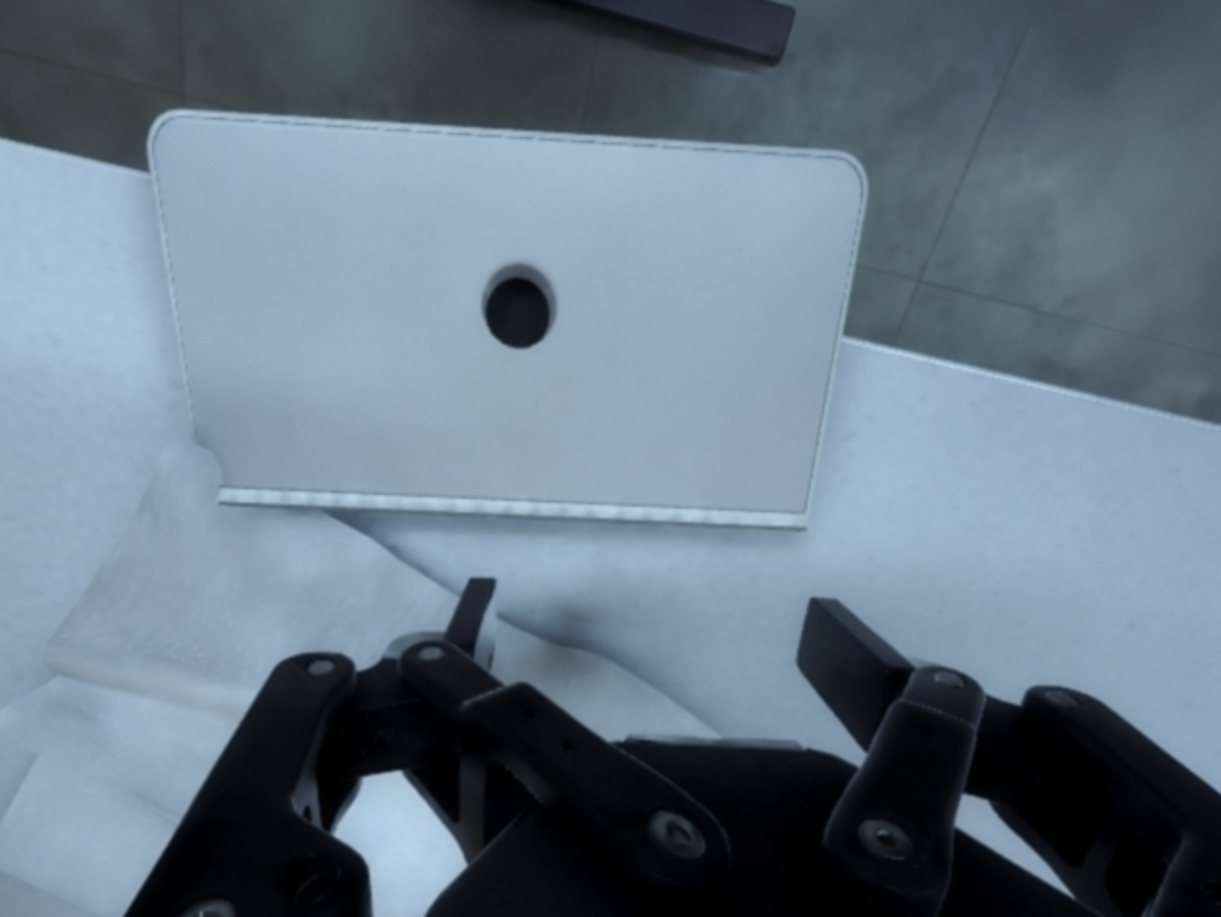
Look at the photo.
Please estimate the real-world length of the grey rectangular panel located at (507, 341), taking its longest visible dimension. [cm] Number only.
17.6

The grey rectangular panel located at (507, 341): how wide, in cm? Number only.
9.7

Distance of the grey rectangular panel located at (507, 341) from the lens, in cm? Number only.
16.6

